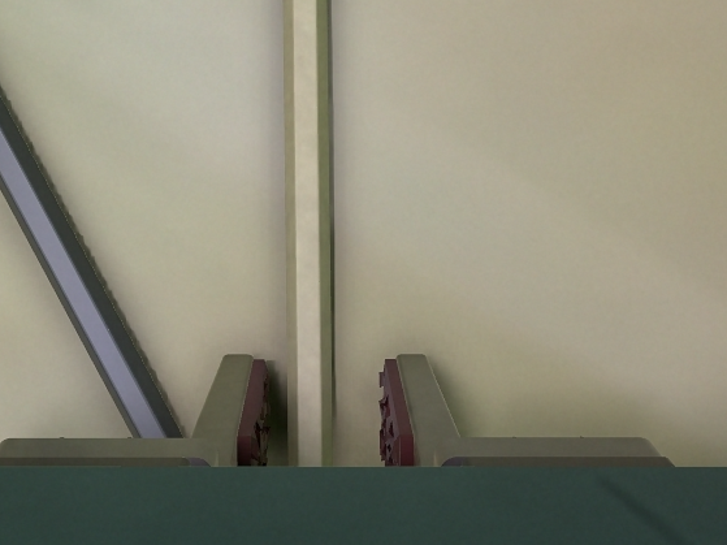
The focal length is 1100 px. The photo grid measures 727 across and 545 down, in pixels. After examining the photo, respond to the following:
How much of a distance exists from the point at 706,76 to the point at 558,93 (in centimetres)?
2.7

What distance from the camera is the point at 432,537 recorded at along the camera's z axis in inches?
3.81

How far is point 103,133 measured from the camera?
0.201m

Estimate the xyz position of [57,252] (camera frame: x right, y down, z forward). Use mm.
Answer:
(-54, -3, 193)

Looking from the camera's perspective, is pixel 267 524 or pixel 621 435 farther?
pixel 621 435

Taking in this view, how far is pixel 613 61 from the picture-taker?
0.668 feet

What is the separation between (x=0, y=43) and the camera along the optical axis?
7.89 inches

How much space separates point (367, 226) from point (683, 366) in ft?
0.206

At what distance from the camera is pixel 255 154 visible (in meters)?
0.201

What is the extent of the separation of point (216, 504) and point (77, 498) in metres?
0.013

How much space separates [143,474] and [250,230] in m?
0.095

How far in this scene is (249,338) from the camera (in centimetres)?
20.1

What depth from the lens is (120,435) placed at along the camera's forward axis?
20.0cm

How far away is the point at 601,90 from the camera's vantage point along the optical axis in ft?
0.667

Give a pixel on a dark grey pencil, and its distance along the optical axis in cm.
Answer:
[139, 411], 19.3 cm

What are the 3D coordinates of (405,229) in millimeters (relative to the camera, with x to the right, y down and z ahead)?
(8, -8, 202)

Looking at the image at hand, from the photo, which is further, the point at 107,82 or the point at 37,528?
the point at 107,82

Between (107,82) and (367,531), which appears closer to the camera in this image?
(367,531)
